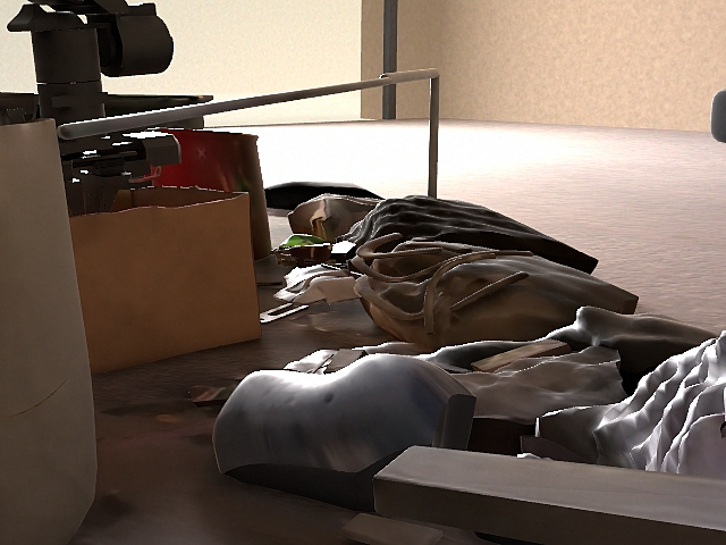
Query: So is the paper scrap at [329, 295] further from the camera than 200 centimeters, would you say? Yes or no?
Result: no
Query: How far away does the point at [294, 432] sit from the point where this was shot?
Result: 61.2 centimeters
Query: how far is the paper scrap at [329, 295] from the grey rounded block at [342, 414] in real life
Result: 40.5 centimeters
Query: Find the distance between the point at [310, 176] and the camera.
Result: 244.5 centimeters
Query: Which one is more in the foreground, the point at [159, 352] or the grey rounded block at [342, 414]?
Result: the grey rounded block at [342, 414]
